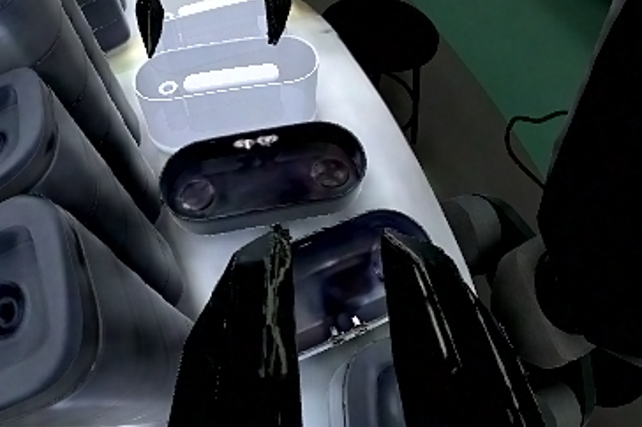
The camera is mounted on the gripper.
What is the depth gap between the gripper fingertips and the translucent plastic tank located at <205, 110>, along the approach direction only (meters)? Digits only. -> 0.255
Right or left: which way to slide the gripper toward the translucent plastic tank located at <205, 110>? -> left
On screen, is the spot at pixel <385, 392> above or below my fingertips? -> below
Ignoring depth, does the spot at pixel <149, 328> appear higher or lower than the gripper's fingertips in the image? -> lower
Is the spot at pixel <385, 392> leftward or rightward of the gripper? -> right
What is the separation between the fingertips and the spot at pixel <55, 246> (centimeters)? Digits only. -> 9.1
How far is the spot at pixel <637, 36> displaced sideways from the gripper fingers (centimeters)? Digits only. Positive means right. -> 13.3
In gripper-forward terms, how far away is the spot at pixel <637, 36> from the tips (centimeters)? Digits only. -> 5.5
